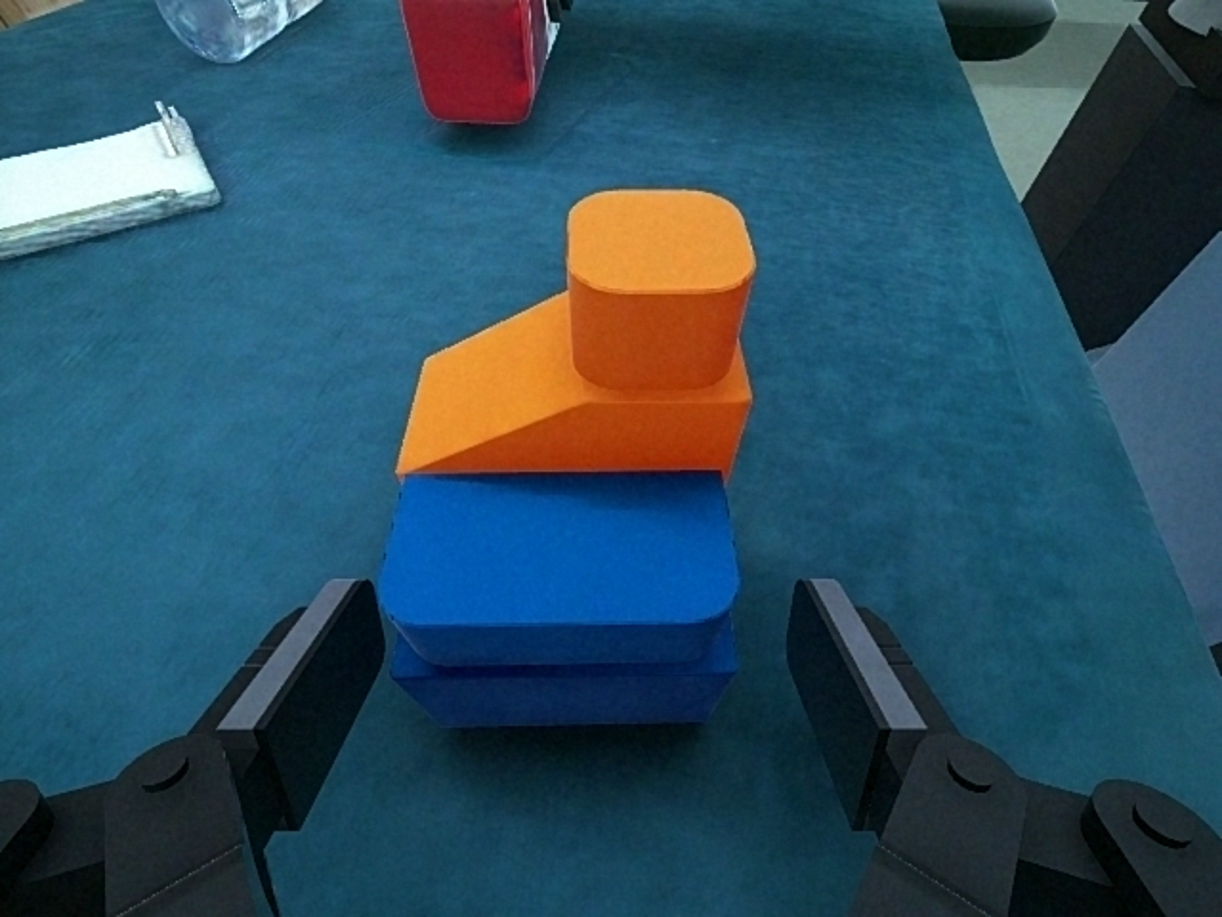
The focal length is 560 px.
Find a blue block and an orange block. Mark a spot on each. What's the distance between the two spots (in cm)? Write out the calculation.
Blue block: pixel (585, 568), depth ~ 9.3 cm
Orange block: pixel (652, 277), depth ~ 7.8 cm
Gap across the image ~ 4.5 cm
Depth gap = 9.3 - 7.8 = 1.5 cm
Total distance = sqrt(gap across the image**2 + depth gap**2) = sqrt(4.5**2 + 1.5**2) = 4.7 cm
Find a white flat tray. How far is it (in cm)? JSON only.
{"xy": [140, 174], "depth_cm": 27.6}
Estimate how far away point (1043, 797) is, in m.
0.07
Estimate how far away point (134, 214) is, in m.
0.26
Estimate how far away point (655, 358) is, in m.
0.09
